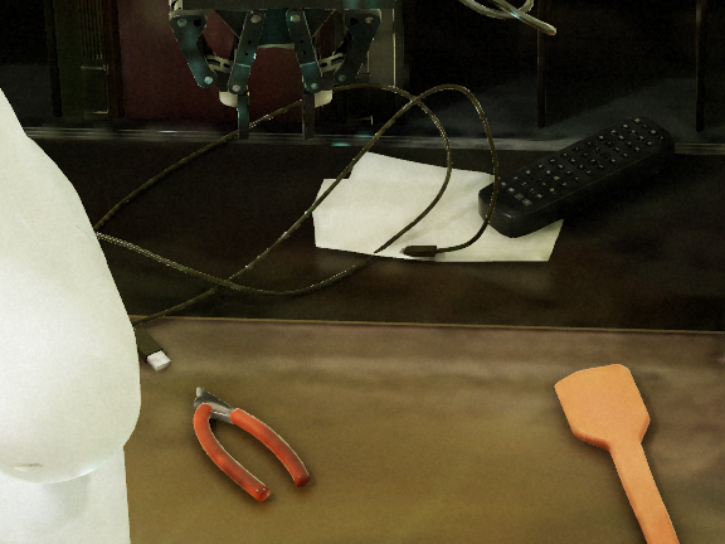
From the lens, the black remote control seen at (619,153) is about 2.72 m away.
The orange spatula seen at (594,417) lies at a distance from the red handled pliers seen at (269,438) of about 0.22 m.
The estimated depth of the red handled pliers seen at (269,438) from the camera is 2.48 m.
